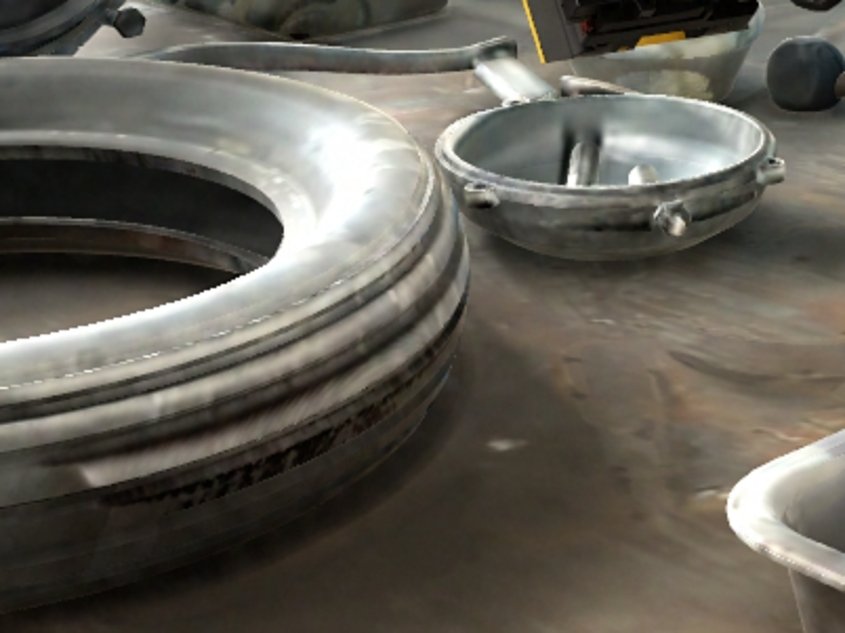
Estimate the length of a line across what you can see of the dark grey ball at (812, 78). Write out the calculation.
Real span ≈ 3.6 cm
Opposite edges: (812, 35), (812, 110)
Apparent span = 110 - 35 = 75 px
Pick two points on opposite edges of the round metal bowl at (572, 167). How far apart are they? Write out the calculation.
Real span ≈ 13.4 cm
Opposite edges: (437, 141), (758, 203)
Apparent span = √((758 - 437)² + (203 - 141)²) = 327 px
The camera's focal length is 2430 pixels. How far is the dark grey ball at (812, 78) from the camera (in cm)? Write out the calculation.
Distance from the camera = focal length · real span / apparent span = 2430 · 3.6 / 75 = 116.6 cm
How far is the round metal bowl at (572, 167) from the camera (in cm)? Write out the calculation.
Distance from the camera = focal length · real span / apparent span = 2430 · 13.4 / 327 = 99.6 cm
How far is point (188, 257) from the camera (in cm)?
99.3
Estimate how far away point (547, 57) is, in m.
0.937
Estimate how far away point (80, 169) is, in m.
1.064
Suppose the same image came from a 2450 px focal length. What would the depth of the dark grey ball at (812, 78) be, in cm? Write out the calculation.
Distance from the camera = focal length · real span / apparent span = 2450 · 3.6 / 75 = 117.6 cm
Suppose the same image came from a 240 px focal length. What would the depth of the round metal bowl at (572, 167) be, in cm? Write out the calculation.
Distance from the camera = focal length · real span / apparent span = 240 · 13.4 / 327 = 9.8 cm
